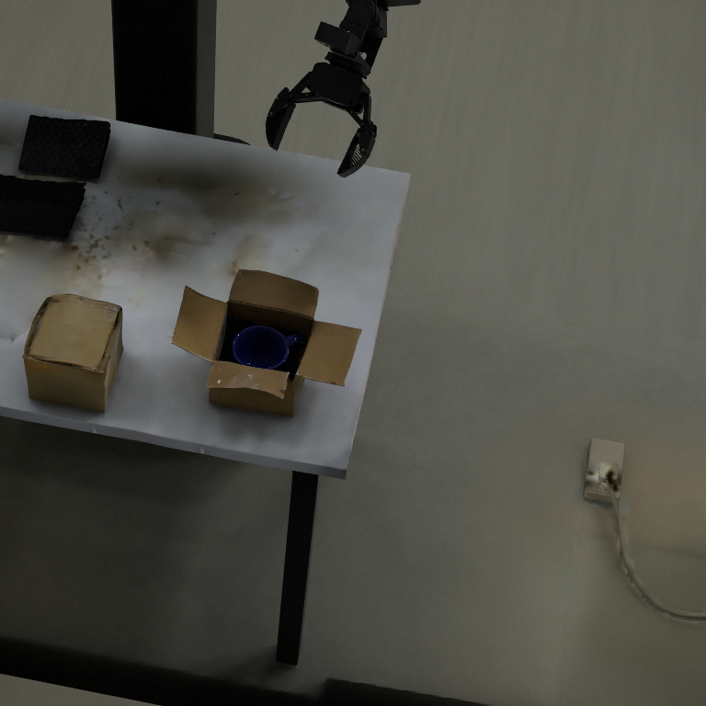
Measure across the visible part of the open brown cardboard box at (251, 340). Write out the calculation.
Real size: about 25.8 cm
Edges: (176, 322), (351, 364)
Size in the image = sqrt((351 - 176)^2 + (364 - 322)^2) = 180 px
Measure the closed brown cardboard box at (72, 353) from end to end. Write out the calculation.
Real size: about 16.1 cm
Edges: (61, 404), (85, 296)
Size in the image = sqrt((85 - 61)^2 + (404 - 296)^2) = 111 px
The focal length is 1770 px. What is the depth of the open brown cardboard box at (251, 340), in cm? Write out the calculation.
Distance from the camera = focal length * real size / size in the image = 1770 * 25.8 / 180 = 253.7 cm
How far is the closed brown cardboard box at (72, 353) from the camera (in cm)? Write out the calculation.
Distance from the camera = focal length * real size / size in the image = 1770 * 16.1 / 111 = 256.7 cm
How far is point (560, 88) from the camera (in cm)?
410.9
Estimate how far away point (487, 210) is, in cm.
386.2
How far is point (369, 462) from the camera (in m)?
3.44
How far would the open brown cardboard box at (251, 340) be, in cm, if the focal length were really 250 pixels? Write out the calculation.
Distance from the camera = focal length * real size / size in the image = 250 * 25.8 / 180 = 35.8 cm
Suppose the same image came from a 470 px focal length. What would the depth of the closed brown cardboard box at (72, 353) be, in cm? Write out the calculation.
Distance from the camera = focal length * real size / size in the image = 470 * 16.1 / 111 = 68.2 cm
